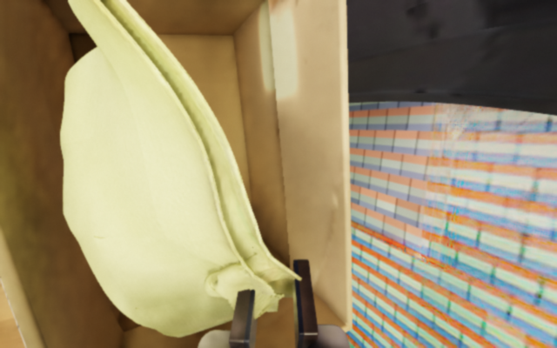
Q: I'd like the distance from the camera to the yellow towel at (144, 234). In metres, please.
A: 0.109 m
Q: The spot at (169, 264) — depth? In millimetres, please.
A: 118 mm
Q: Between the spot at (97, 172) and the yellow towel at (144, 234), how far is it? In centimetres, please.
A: 3.9 cm
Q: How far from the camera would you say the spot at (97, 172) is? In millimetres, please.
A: 119 mm
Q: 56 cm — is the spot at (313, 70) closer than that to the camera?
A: Yep
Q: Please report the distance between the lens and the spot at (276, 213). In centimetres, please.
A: 43.1 cm
